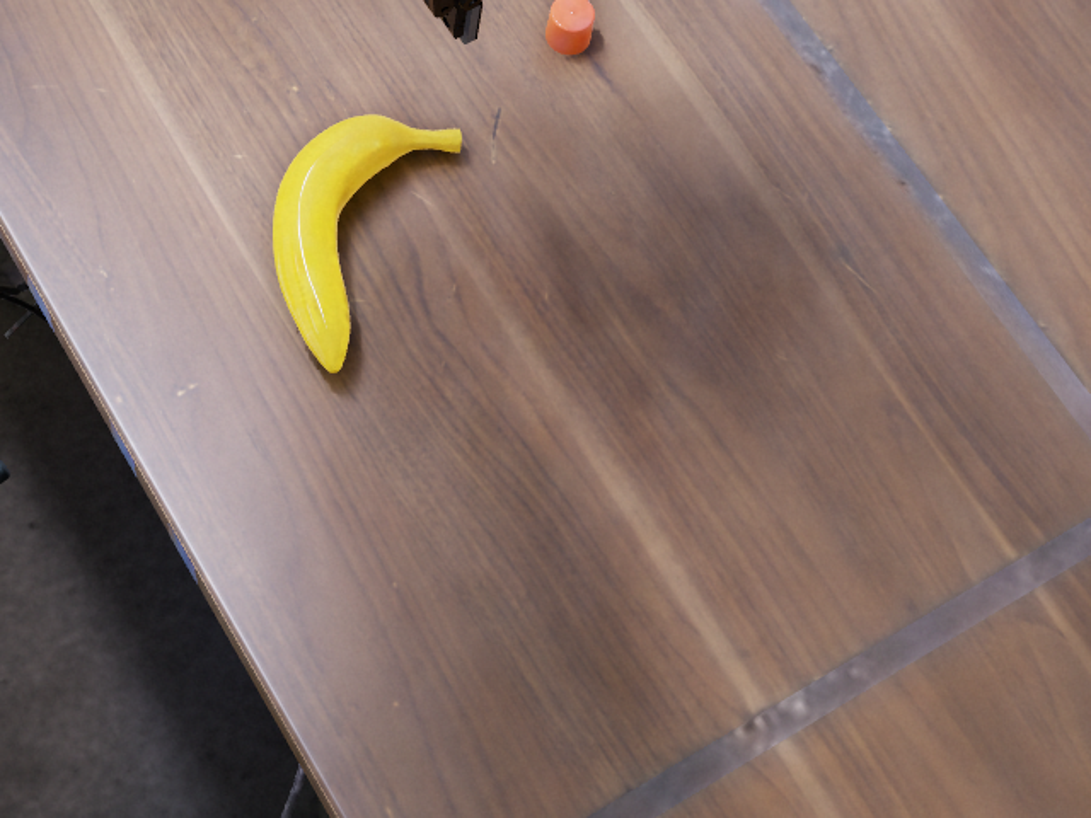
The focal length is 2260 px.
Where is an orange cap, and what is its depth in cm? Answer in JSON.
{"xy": [570, 29], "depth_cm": 131.8}
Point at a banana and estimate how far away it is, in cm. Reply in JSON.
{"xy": [312, 200], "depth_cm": 124.4}
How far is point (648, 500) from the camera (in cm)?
122.9
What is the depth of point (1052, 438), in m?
1.272
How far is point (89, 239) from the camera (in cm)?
125.5
